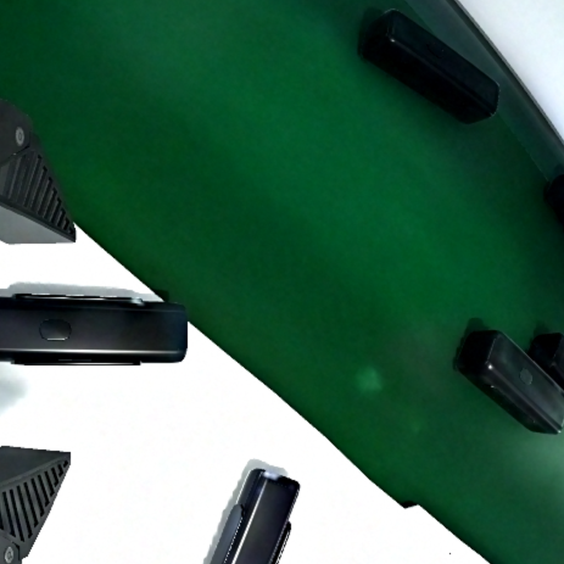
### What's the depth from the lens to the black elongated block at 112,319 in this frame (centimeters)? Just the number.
23.7

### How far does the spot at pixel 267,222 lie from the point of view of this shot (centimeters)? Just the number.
30.5

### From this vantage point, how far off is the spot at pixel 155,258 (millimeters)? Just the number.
275

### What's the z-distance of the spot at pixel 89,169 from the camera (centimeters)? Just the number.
26.4

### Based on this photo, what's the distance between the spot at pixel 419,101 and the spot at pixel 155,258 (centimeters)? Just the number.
20.9

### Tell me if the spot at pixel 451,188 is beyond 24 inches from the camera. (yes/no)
no

